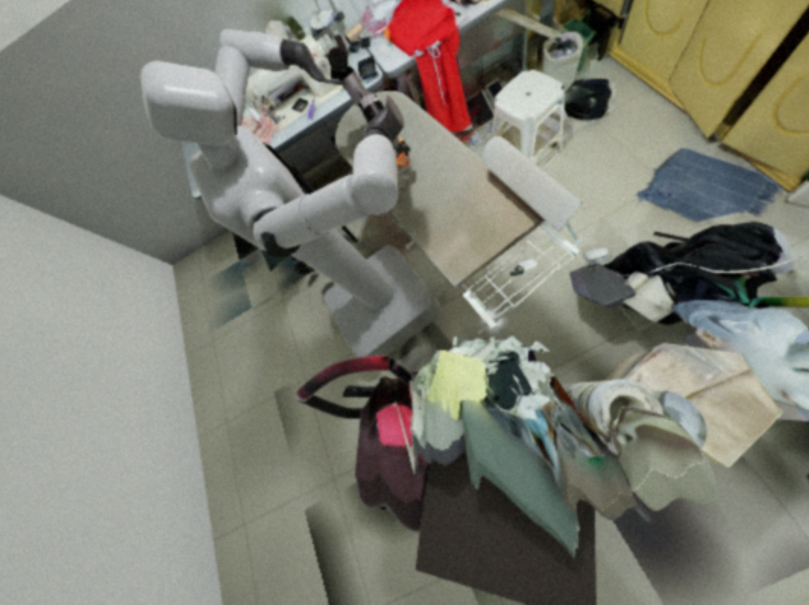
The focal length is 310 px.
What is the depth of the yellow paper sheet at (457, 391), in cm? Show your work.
True size ≈ 16.7 cm
Opposite edges: (451, 415), (468, 356)
Size in the image = √((468 − 451)² + (415 − 356)²) = 61 px
Depth = focal length × true size / size in the image = 310 × 16.7 / 61 = 84.9 cm
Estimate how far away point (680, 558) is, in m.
1.255
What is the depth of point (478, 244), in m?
0.958
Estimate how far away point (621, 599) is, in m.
1.263
